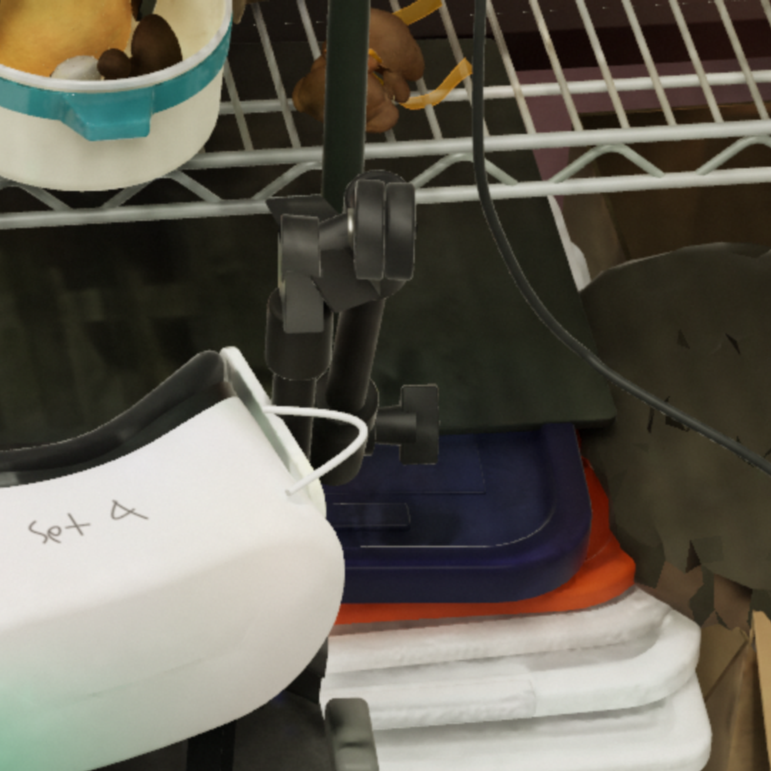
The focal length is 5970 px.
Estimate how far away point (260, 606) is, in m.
2.001
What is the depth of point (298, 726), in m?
2.157
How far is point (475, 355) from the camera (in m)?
2.943
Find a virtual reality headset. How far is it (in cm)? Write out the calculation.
Location: (166, 592)
Opposite edges: (18, 449), (102, 766)
Span in pixels = √((102 - 18)² + (766 - 449)²) = 328 px
Real span ≈ 11.2 cm
Distance from the camera = focal length · real span / span in pixels = 5970 · 11.2 / 328 = 203.9 cm
